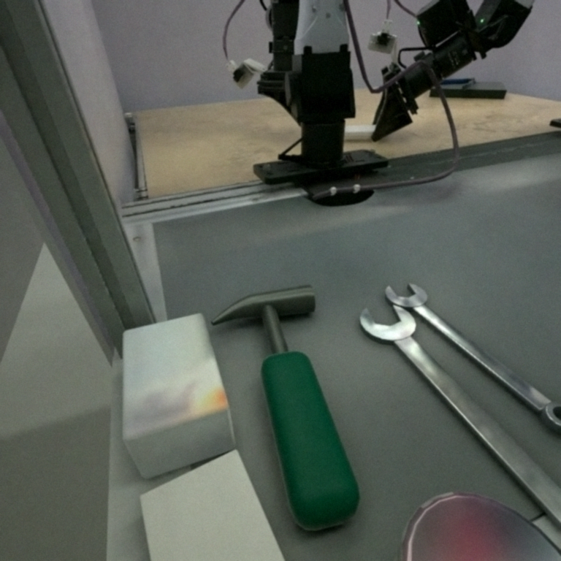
is the white box at (182, 355) further away than 50 centimeters from cam
Answer in JSON. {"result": false}
What is the direct line distance between the dark flat box at (486, 93) and the long spanner at (539, 481)? [cm] Round it. Answer in JSON. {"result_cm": 115}
What is the distance between the white box at (182, 355) and the small hammer at (322, 497), measured point to point? [cm] Round it. Answer in JSON. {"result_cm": 11}
Which has more distance from the camera: the small hammer at (322, 497) or the dark flat box at (486, 93)? Answer in JSON. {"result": "dark flat box"}
